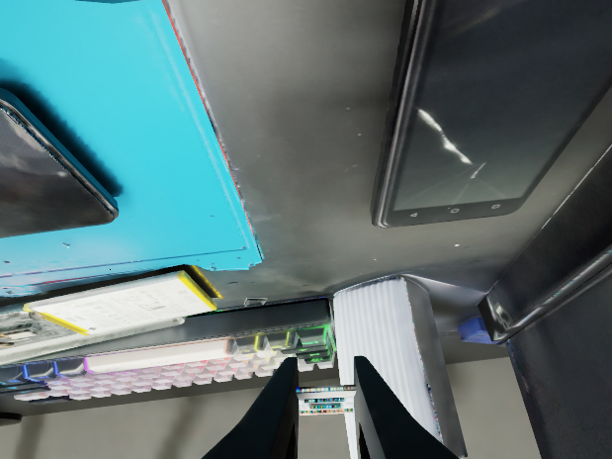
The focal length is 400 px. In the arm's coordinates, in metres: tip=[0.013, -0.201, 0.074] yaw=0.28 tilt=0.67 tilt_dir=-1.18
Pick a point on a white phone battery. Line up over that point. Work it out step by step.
White phone battery: at (131, 305)
Going straight down, the gripper lands at: (301, 127)
Offset right in the image ≈ -0.116 m
Offset up in the image ≈ -0.140 m
Image right, in the arm's axes = (cos(yaw), sin(yaw)) = (cos(0.28), sin(0.28)) = (0.961, 0.276)
Image up, in the arm's axes = (-sin(yaw), cos(yaw)) = (-0.276, 0.961)
Move = offset right × image right + offset up × image up = -0.116 × (0.961, 0.276) + (-0.140) × (-0.276, 0.961) = (-0.073, -0.167) m
Goal = tip + move = (0.013, -0.201) + (-0.073, -0.167) = (-0.060, -0.368) m
Length of the move = √((-0.073)² + (-0.167)²) = 0.182 m
Lined up before moving (within 0.02 m)? 0.182 ≥ 0.02, so no
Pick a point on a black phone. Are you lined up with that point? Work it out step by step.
Black phone: at (499, 101)
Going straight down, the gripper lands at: (301, 127)
Offset right in the image ≈ 0.070 m
Offset up in the image ≈ 0.016 m
Image right, in the arm's axes = (cos(yaw), sin(yaw)) = (cos(0.28), sin(0.28)) = (0.961, 0.276)
Image up, in the arm's axes = (-sin(yaw), cos(yaw)) = (-0.276, 0.961)
Move = offset right × image right + offset up × image up = 0.070 × (0.961, 0.276) + 0.016 × (-0.276, 0.961) = (0.063, 0.035) m
Goal = tip + move = (0.013, -0.201) + (0.063, 0.035) = (0.076, -0.166) m
Length of the move = √(0.063² + 0.035²) = 0.072 m
Lined up (within 0.02 m)? 0.072 ≥ 0.02, so no
